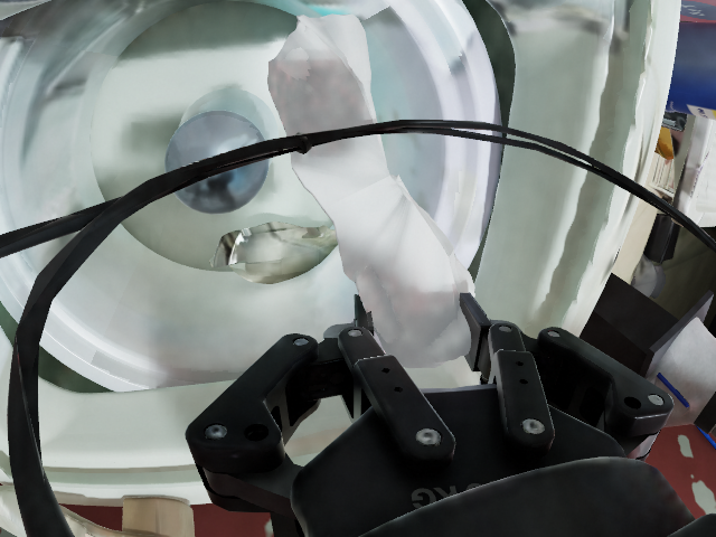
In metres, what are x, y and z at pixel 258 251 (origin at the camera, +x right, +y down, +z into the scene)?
(-0.130, -0.023, 0.466)

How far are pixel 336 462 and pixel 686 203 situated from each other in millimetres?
618

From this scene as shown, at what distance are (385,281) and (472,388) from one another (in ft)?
0.215

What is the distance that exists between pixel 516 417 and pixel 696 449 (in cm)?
186.5

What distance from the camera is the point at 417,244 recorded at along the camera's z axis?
149 millimetres

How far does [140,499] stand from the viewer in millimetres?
237

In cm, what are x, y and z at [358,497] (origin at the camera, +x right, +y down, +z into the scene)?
(0.0, 4.5, 6.2)

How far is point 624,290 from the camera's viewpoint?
55.5 centimetres

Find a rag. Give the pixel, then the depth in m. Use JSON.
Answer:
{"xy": [270, 262], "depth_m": 0.482}

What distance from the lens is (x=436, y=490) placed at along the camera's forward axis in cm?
6.3

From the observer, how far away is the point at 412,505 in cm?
6.0

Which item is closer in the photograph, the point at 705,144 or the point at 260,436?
the point at 260,436

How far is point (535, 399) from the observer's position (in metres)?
0.080

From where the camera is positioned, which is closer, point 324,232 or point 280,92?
point 280,92

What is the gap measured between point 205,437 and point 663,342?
1.844ft

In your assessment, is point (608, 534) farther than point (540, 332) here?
No

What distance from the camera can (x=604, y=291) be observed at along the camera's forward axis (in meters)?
0.572

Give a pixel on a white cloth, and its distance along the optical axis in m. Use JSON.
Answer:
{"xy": [401, 239], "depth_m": 0.149}

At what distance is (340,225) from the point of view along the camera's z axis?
0.144 metres
